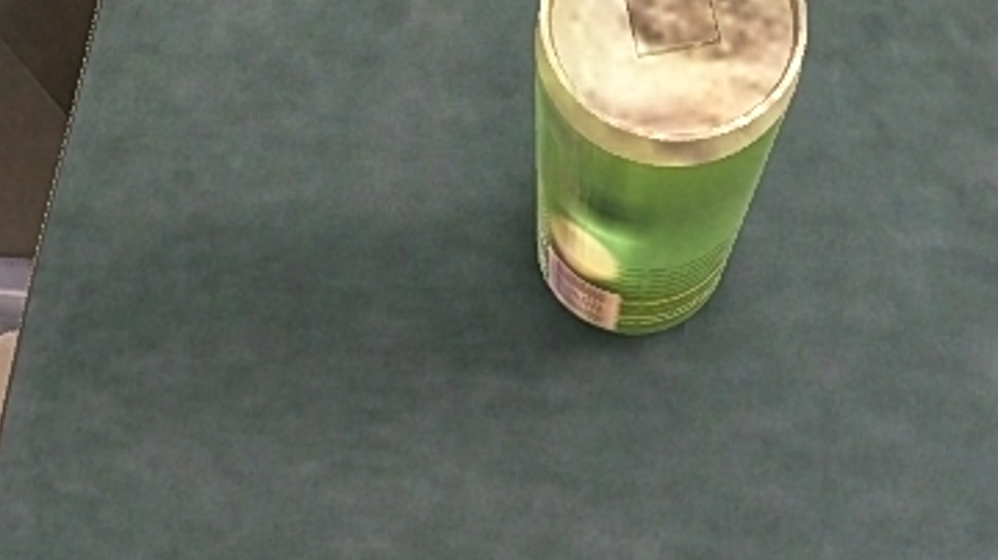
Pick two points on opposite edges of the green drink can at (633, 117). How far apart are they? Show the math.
Physical span ≈ 5.7 cm
Endpoints: (535, 117), (783, 117)
Span in pixels = 783 - 535 = 248 px
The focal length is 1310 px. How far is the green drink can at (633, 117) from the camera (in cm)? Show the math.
Distance = focal length · physical span / span in pixels = 1310 · 5.7 / 248 = 30.1 cm
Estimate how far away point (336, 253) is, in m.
0.410
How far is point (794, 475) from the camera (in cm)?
38.9
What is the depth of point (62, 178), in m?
0.418
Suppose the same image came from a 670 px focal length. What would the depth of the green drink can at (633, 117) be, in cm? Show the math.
Distance = focal length · physical span / span in pixels = 670 · 5.7 / 248 = 15.4 cm
